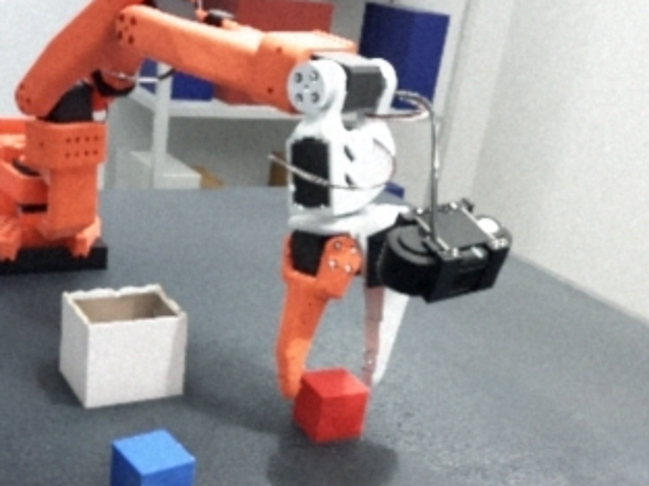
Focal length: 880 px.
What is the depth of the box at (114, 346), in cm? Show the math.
Real size ≈ 7.7 cm
Opposite edges: (60, 352), (186, 339)
Size in pixels = √((186 - 60)² + (352 - 339)²) = 127 px
Depth = focal length × real size / size in pixels = 880 × 7.7 / 127 = 53.4 cm
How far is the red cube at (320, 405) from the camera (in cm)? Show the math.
Real size ≈ 4.2 cm
Opposite edges: (294, 405), (367, 405)
Size in pixels = 367 - 294 = 73 px
Depth = focal length × real size / size in pixels = 880 × 4.2 / 73 = 50.6 cm
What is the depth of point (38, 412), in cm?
48.4
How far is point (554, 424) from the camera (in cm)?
54.5
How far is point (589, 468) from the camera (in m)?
0.50
